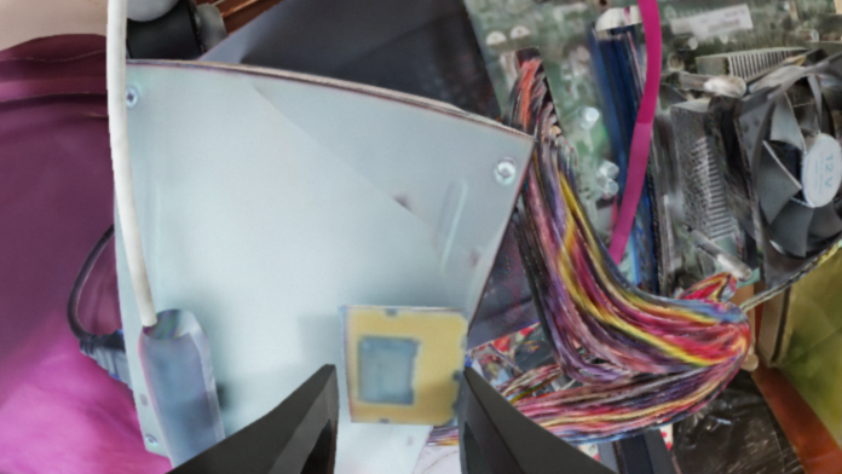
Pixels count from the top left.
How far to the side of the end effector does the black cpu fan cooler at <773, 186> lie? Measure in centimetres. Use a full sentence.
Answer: The side offset from the fingertips to the black cpu fan cooler at <773, 186> works out to 13.8 cm right.
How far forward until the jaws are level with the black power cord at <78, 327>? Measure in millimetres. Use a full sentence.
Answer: Depth-wise, along the approach, the black power cord at <78, 327> lies in front of the fingers by 46 mm.
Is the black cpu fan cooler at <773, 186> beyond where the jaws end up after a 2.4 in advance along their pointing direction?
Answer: nope
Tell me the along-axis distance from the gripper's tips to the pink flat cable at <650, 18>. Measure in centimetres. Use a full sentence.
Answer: Along where the gripper points, the separation between its tips and the pink flat cable at <650, 18> is 3.9 cm.
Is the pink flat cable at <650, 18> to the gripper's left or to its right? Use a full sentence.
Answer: With respect to the fingers, the pink flat cable at <650, 18> is located on the right.
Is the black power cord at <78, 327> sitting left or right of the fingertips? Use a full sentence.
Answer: With the gripper as reference, the black power cord at <78, 327> sits to the left.
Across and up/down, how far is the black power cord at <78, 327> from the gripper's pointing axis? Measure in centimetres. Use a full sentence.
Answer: To center the black power cord at <78, 327> on the tool axis, the gripper moves 15.2 cm left and 1.4 cm down.
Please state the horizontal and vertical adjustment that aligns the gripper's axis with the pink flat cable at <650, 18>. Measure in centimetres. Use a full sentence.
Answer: The sideways and vertical offset from the gripper's axis to the pink flat cable at <650, 18> is 7.8 cm right and 10.2 cm up.
